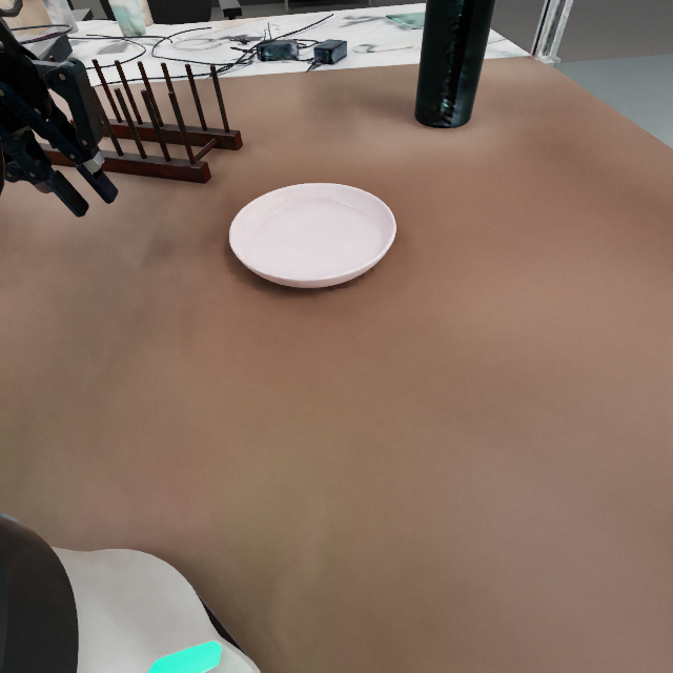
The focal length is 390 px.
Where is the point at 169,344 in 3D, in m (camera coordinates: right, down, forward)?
(-0.152, 0.007, 0.358)

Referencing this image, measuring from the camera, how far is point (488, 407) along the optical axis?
30.5 cm

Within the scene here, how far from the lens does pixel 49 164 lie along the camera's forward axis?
0.359 meters

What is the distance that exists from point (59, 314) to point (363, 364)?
305 mm

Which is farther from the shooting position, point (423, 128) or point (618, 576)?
point (423, 128)

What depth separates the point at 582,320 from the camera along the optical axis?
36.1 cm

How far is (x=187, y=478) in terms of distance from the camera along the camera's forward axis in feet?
0.906

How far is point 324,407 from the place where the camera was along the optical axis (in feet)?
1.017

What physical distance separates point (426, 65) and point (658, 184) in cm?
36.2

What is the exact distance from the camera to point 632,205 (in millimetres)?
480

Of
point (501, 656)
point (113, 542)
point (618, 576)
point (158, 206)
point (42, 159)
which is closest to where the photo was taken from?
point (501, 656)

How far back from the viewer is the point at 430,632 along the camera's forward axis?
21.6 centimetres

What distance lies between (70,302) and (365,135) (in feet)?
1.613

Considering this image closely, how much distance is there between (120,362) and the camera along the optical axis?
0.346 meters

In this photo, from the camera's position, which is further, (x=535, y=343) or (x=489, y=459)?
(x=535, y=343)

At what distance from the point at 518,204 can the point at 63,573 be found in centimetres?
53.8

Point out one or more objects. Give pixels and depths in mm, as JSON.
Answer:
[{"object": "vase", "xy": [444, 29], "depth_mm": 544}, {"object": "mint cup", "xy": [126, 21], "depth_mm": 1083}, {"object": "brown dish rack", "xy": [199, 136], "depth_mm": 612}, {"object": "pale pink plate", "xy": [360, 230], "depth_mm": 456}, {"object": "power brick", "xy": [287, 48], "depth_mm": 905}]

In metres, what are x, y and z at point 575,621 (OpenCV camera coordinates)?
(0.132, 0.158, 0.217)
